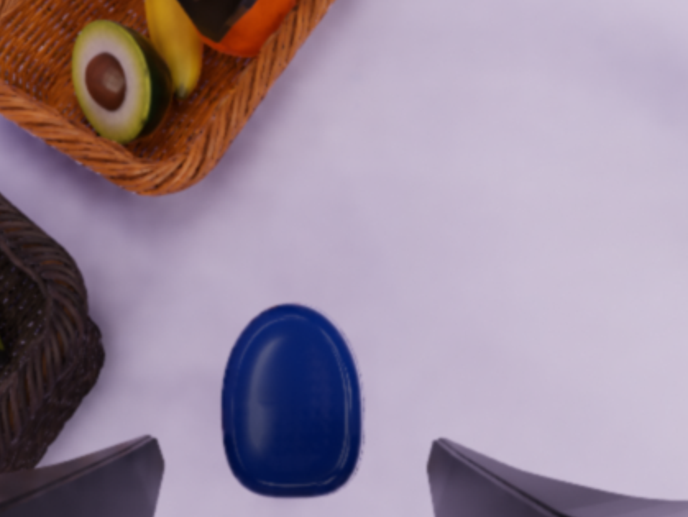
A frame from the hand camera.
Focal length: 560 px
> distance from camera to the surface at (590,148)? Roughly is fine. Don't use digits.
thirty-three centimetres
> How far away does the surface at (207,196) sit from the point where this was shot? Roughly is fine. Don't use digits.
thirty-one centimetres
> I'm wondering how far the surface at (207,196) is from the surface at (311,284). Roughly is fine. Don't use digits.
eight centimetres
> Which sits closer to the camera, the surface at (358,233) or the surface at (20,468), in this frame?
the surface at (20,468)
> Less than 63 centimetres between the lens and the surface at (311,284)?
yes
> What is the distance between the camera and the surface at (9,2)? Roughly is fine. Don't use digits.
twenty-seven centimetres
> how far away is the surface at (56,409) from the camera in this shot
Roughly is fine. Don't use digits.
twenty-four centimetres
